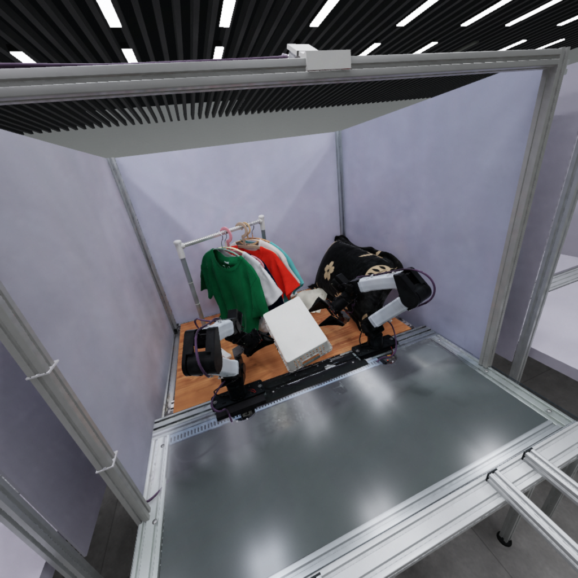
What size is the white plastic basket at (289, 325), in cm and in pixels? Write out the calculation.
Real span ≈ 29.1 cm
Edge pixels: (280, 304), (312, 362)
Span in pixels = sqrt((312 - 280)^2 + (362 - 304)^2) = 66 px
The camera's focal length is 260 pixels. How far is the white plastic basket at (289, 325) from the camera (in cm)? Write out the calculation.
Distance from the camera = focal length * real span / span in pixels = 260 * 29.1 / 66 = 114.6 cm
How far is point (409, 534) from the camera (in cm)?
57.5
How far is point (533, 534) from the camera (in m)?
1.09
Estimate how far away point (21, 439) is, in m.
0.58
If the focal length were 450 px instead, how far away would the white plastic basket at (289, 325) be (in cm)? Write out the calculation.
Distance from the camera = focal length * real span / span in pixels = 450 * 29.1 / 66 = 198.4 cm
